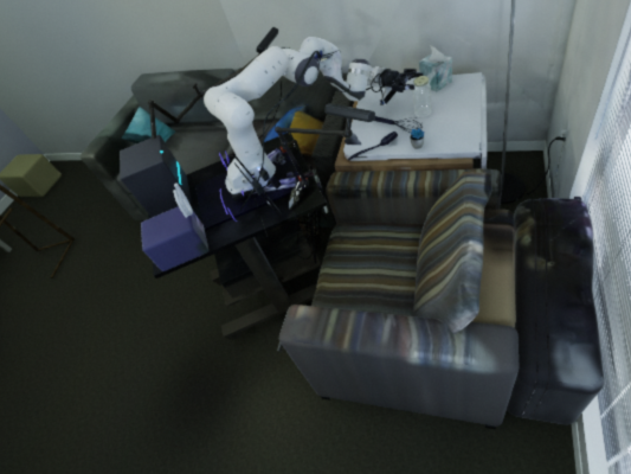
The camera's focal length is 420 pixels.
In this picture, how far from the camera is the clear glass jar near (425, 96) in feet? 6.1
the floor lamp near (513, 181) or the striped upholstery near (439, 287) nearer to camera striped upholstery
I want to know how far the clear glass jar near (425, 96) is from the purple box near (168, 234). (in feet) 4.1
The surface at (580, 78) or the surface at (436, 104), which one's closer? surface at (580, 78)
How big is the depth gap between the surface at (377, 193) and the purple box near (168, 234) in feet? 0.9
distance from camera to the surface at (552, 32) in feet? 6.6
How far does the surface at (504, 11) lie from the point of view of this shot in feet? 6.6
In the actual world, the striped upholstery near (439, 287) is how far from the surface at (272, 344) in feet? 3.5
